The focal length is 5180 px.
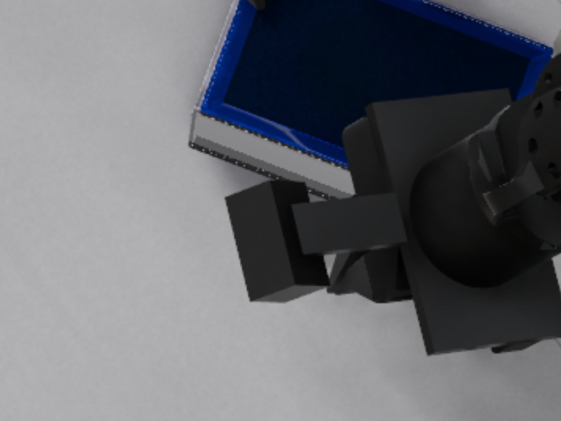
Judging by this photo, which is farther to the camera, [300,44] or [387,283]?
[300,44]

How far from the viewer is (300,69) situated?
2.193 meters

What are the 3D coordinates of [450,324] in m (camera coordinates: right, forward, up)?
(0.066, 2.013, -0.044)

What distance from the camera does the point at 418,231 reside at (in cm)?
201.5

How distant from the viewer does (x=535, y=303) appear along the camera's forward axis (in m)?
2.036

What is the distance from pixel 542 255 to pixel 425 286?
0.052m

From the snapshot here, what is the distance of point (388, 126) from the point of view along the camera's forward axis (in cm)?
202.7

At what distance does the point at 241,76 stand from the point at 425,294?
21.1cm

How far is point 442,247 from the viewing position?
200.7 centimetres

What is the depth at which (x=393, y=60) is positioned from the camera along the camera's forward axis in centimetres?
220.0

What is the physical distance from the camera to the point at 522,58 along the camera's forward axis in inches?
86.96

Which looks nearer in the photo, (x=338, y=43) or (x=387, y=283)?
(x=387, y=283)

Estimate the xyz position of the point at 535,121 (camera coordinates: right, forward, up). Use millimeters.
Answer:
(95, 1924, 33)

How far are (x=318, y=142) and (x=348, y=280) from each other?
0.123m

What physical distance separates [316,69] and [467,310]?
0.686ft

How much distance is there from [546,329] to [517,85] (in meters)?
0.198

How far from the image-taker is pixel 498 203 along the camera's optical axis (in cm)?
194.0

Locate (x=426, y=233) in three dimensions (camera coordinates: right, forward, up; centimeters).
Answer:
(5.7, 201.1, -0.9)

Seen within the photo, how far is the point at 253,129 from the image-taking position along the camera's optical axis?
2184 mm

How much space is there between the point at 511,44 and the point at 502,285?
0.673 feet
